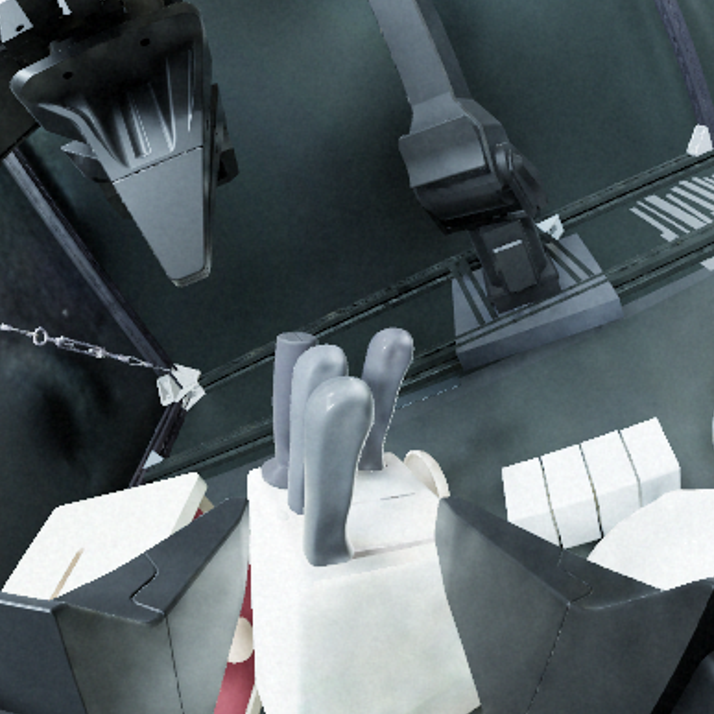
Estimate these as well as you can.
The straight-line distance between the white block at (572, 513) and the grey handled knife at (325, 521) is 15.4 cm.
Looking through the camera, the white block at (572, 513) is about 23.3 cm away.
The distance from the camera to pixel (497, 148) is 35.3 cm.
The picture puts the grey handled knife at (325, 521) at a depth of 13.6 cm.
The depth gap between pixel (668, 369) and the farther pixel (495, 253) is 8.8 cm.
